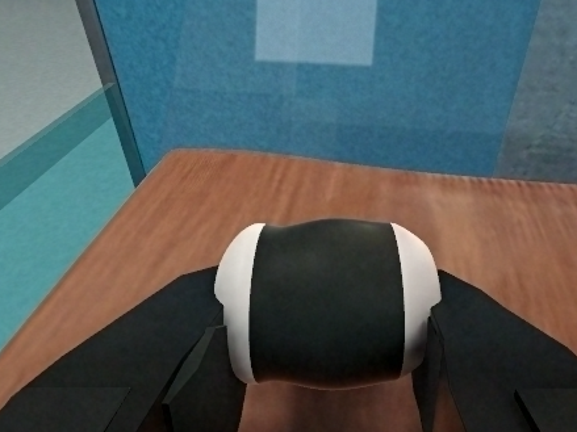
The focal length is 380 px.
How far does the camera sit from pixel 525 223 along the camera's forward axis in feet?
0.412

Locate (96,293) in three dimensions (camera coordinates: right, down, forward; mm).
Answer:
(-55, 23, 121)

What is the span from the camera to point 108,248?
0.134 meters

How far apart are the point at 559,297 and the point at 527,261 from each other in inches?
0.54

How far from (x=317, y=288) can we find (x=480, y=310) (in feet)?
0.083

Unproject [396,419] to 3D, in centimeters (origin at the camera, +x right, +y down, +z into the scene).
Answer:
(2.4, 4.6, 8.6)

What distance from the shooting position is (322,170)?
0.157 metres

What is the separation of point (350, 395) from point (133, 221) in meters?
0.095

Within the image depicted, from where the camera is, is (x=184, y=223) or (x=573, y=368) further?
(x=184, y=223)

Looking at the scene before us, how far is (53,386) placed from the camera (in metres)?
0.045

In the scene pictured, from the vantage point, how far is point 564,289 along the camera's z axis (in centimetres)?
10.5

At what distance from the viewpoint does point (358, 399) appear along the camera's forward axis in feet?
0.295

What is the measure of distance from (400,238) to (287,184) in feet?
0.301

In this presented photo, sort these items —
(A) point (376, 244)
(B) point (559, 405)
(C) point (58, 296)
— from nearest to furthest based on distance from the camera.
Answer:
(B) point (559, 405)
(A) point (376, 244)
(C) point (58, 296)

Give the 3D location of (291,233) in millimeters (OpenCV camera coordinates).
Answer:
(1, 3, 67)

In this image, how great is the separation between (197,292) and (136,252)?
7.5cm

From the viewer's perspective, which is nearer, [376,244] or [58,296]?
[376,244]

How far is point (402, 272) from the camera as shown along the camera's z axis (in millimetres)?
59

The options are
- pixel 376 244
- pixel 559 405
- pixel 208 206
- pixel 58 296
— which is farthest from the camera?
pixel 208 206

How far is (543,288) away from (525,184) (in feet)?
0.168

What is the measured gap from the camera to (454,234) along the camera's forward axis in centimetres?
12.5

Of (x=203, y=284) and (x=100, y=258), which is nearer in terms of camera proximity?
(x=203, y=284)

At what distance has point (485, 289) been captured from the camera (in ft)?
0.354
